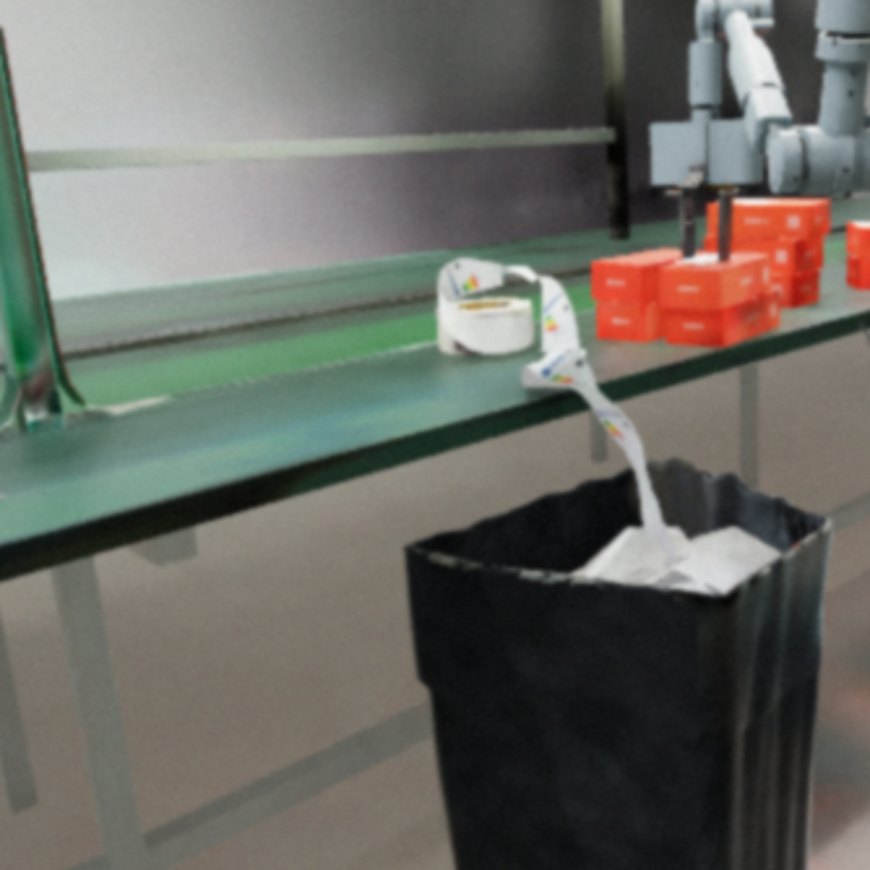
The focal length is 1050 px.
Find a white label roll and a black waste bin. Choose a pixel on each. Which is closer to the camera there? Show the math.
White label roll: pixel (467, 334), depth ≈ 144.0 cm
Black waste bin: pixel (649, 699), depth ≈ 106.3 cm
Comparison: 106.3 < 144.0
Answer: black waste bin
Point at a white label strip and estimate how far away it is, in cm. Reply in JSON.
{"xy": [576, 371], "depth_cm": 116.7}
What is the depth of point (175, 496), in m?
0.912
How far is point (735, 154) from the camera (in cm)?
137.5
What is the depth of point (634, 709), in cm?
107.9
